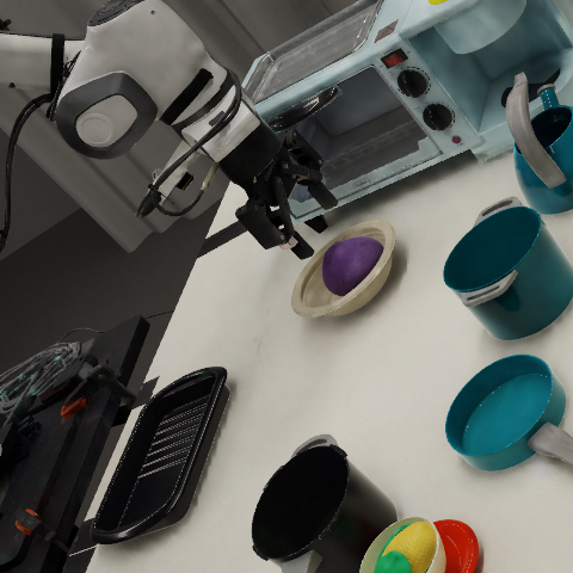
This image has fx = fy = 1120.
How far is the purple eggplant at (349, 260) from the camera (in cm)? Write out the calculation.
True size ≈ 8.3 cm
Opposite edges: (325, 285), (372, 238)
Size in pixels = √((372 − 325)² + (285 − 238)²) = 66 px
Depth = focal length × true size ÷ size in pixels = 1120 × 8.3 ÷ 66 = 140.8 cm
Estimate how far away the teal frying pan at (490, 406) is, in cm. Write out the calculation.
True size ≈ 9.3 cm
Opposite edges: (475, 467), (564, 412)
Size in pixels = √((564 − 475)² + (467 − 412)²) = 105 px
Depth = focal length × true size ÷ size in pixels = 1120 × 9.3 ÷ 105 = 99.2 cm
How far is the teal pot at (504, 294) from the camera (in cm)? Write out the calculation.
True size ≈ 10.9 cm
Opposite edges: (467, 310), (552, 236)
Size in pixels = √((552 − 467)² + (310 − 236)²) = 113 px
Depth = focal length × true size ÷ size in pixels = 1120 × 10.9 ÷ 113 = 108.0 cm
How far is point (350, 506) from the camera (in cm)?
95.9
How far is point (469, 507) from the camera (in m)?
0.978
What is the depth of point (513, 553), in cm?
90.8
